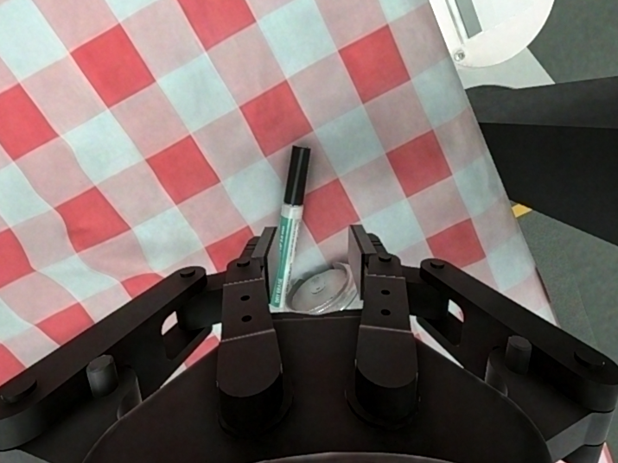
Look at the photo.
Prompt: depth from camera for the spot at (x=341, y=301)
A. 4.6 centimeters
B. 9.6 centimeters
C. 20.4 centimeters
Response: C. 20.4 centimeters

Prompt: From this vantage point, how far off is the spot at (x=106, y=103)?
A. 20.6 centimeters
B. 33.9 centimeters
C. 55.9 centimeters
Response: A. 20.6 centimeters

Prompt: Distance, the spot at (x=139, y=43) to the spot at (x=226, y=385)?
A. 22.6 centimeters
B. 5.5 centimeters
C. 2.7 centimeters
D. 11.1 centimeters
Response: A. 22.6 centimeters

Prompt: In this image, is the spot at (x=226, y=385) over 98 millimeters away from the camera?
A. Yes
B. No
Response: B. No

